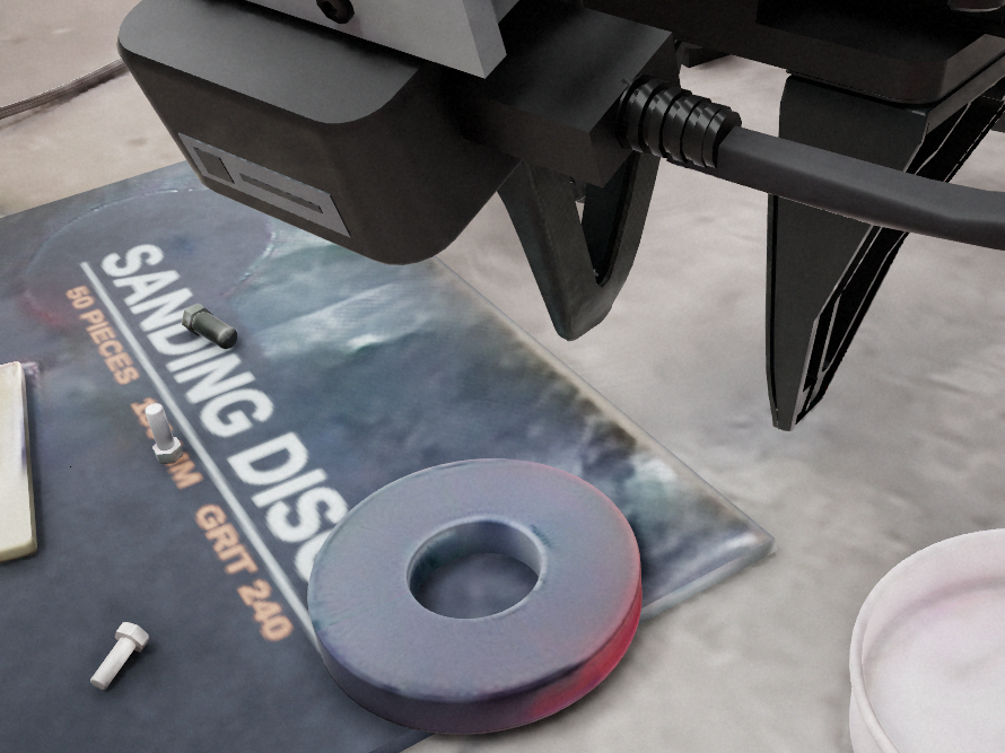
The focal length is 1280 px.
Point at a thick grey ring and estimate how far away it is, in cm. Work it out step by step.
Location: (387, 537)
Endpoints: (315, 636), (640, 555)
Size in the image = sqrt((640 - 315)**2 + (636 - 555)**2) = 335 px
True size ~ 9.5 cm
Distance from the camera = focal length * true size / size in the image = 1280 * 9.5 / 335 = 36.3 cm
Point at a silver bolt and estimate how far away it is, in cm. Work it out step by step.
Location: (114, 660)
Endpoints: (98, 687), (138, 626)
Size in the image = sqrt((138 - 98)**2 + (687 - 626)**2) = 73 px
True size ~ 2.0 cm
Distance from the camera = focal length * true size / size in the image = 1280 * 2.0 / 73 = 35.1 cm
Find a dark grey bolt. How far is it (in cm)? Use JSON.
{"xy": [215, 326], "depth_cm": 49.0}
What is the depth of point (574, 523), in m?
0.385
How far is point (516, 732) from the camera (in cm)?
35.0
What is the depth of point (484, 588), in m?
0.386
